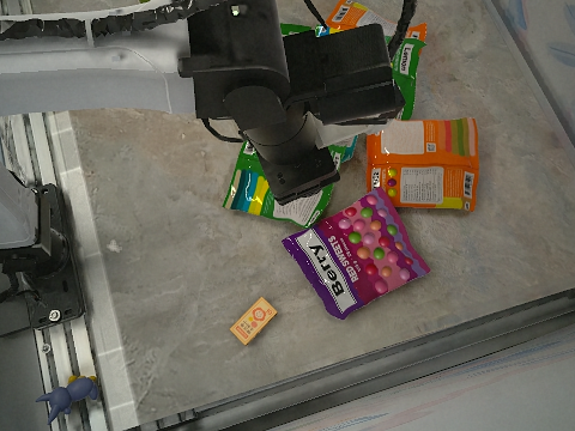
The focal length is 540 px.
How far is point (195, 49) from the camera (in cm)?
33.5
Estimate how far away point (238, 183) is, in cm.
75.8
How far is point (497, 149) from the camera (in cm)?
78.3
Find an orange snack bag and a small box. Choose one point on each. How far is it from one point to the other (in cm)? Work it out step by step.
Orange snack bag: pixel (436, 170), depth: about 73.9 cm
Small box: pixel (246, 327), depth: about 70.9 cm
Difference in the image plane: about 33.4 cm
Depth difference = 73.9 - 70.9 = 3.0 cm
Straight-line distance = sqrt(difference in the image plane^2 + depth difference^2) = sqrt(33.4^2 + 3.0^2) = 33.5 cm
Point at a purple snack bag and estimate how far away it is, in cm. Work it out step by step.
Pixel: (332, 248)
Edge pixels: (309, 282), (405, 228)
Span in the image = sqrt((405 - 309)^2 + (282 - 228)^2) = 110 px
Physical span: about 14.9 cm
Depth = focal length * physical span / span in the image = 540 * 14.9 / 110 = 73.1 cm
